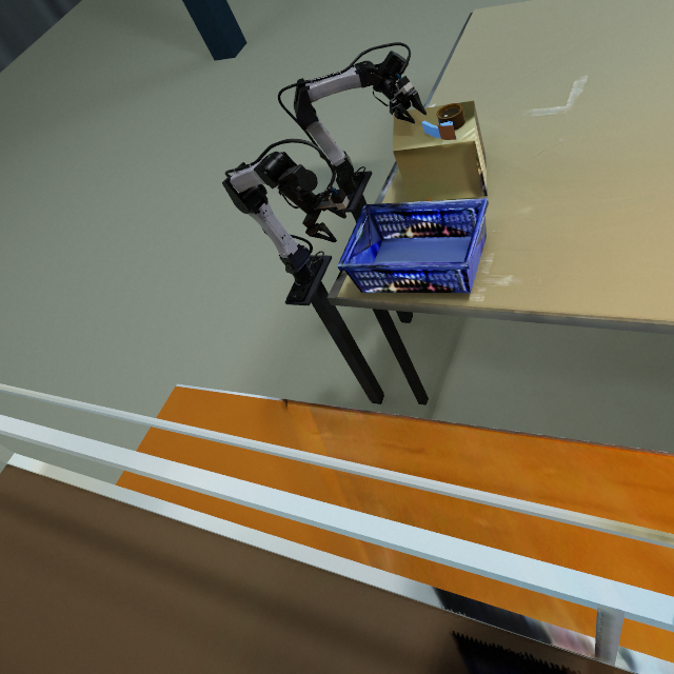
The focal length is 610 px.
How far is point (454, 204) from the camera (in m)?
1.923
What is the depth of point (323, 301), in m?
2.180
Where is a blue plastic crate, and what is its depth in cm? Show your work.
Position in the image: (442, 250)
Edge pixels: (346, 245), (484, 245)
Span in the image = 484 - 346 = 138 px
Actual span: about 43.6 cm
Distance = focal length * actual span / span in the image = 610 * 43.6 / 138 = 192.7 cm
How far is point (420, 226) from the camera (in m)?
2.041
